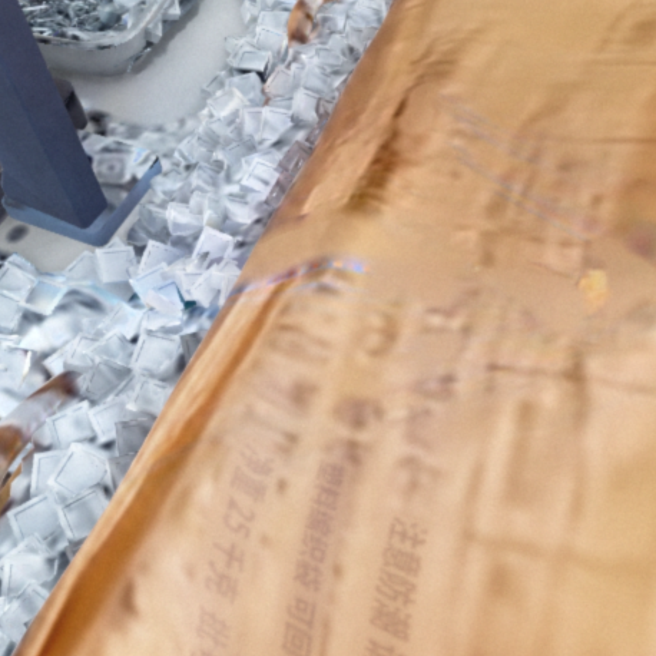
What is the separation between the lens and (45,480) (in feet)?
1.35

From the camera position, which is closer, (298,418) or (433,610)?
(433,610)

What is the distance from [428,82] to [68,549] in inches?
10.78

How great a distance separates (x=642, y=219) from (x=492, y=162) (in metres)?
0.08

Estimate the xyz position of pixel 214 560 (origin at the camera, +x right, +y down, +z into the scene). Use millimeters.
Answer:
(-38, 80, 318)

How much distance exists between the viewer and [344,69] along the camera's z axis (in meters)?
0.54

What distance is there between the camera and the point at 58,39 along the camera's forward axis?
0.56m

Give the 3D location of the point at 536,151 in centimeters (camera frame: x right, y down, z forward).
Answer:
(9.5, -8.1, 39.9)

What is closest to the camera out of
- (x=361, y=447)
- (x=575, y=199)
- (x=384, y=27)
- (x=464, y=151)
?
(x=361, y=447)

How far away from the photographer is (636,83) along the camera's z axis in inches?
16.17

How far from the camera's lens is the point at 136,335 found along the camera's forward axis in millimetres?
457

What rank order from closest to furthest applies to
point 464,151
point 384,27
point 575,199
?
point 575,199, point 464,151, point 384,27

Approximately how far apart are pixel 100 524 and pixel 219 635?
0.223 ft

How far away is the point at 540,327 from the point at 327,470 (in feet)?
0.31

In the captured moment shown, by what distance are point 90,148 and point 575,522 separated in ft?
1.25

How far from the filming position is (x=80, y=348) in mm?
457

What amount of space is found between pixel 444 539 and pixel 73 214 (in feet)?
0.99

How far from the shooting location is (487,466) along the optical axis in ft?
1.01

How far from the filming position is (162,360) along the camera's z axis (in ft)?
1.43

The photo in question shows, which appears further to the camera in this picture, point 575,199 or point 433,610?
point 575,199

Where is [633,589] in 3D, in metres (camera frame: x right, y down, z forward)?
(0.094, 0.080, 0.272)

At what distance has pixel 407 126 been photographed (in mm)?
430
